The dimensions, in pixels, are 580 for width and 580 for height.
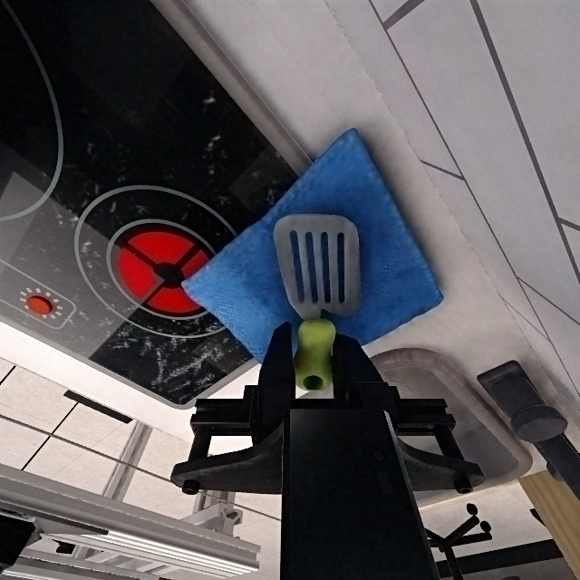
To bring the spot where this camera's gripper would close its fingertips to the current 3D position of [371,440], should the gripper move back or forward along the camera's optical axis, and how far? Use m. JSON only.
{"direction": "back", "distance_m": 0.078}

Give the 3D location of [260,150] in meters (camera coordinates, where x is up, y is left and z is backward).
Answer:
(0.057, 0.012, -0.113)

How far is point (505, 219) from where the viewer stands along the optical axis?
0.082m

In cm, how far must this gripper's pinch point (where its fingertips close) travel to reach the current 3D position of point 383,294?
4.4

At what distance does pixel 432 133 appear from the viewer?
87mm

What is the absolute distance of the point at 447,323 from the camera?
170 millimetres

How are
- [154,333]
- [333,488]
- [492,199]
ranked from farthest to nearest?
[154,333]
[492,199]
[333,488]

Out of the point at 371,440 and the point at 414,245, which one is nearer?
the point at 371,440

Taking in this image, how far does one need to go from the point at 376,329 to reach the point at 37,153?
182 mm

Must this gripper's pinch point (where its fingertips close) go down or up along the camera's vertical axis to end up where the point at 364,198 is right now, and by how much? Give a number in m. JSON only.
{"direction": "up", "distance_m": 0.065}

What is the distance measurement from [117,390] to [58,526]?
0.118 m

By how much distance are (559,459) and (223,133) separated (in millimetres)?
274

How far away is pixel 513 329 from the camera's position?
17.3cm

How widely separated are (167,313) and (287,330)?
77 mm

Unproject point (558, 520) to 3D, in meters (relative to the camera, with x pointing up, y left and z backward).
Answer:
(-0.215, -0.250, -0.256)

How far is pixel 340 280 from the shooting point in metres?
0.137

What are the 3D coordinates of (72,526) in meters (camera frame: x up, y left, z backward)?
(-0.183, 0.169, -0.213)

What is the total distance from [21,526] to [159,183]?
279mm

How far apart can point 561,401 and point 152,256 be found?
1.022 feet

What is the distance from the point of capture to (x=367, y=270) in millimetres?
135

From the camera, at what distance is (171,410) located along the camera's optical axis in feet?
0.727

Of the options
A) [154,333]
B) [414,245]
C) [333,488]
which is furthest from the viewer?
[154,333]

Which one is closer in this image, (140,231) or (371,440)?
(371,440)

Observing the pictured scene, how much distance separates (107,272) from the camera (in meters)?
0.145

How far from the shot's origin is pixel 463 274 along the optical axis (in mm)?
150

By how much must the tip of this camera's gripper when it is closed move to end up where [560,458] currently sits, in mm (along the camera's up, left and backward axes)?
(-84, -163, -35)

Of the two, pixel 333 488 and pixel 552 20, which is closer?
pixel 552 20
